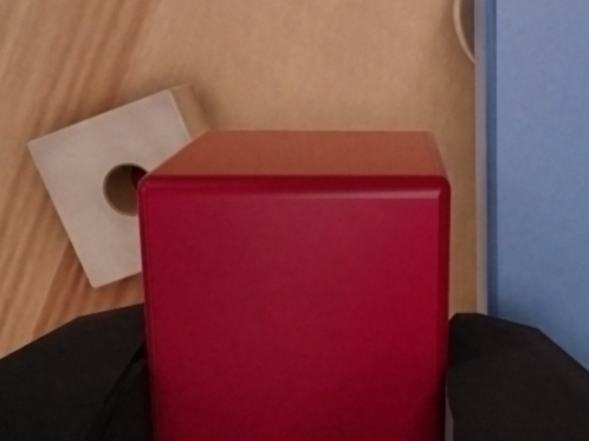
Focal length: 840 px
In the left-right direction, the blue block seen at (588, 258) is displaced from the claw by 3.4 centimetres to the right.
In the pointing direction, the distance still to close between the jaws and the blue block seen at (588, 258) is 1.1 centimetres.
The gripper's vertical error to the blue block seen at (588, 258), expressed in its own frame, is 1.4 centimetres up.
